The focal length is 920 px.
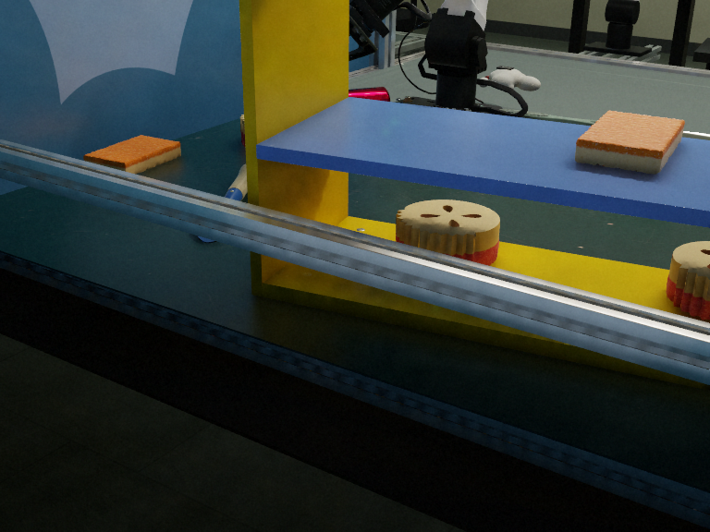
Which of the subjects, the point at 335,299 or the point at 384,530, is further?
the point at 384,530

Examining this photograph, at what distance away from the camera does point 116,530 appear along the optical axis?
5.546ft

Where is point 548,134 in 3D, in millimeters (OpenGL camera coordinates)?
(176, 119, -837)

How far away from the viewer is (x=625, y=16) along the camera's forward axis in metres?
1.991

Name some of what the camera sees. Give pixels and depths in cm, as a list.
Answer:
- orange cleaning sponge [628, 139]: 75.6 cm

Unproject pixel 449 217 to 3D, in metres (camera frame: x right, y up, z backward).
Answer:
(0.092, 0.047, -0.898)

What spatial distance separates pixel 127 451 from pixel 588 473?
56.30 inches

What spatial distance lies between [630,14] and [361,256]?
1499mm

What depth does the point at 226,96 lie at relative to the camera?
1.486m

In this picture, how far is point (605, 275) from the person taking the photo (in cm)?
87.1

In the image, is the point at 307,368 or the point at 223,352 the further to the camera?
the point at 223,352

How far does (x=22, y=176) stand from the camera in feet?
3.004

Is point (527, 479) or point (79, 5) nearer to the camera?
point (527, 479)

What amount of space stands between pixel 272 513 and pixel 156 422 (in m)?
0.412

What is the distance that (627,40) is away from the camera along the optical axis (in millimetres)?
2016

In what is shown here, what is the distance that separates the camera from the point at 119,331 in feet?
3.084

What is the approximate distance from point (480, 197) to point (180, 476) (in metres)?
1.016

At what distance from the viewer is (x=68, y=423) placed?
200.9 centimetres
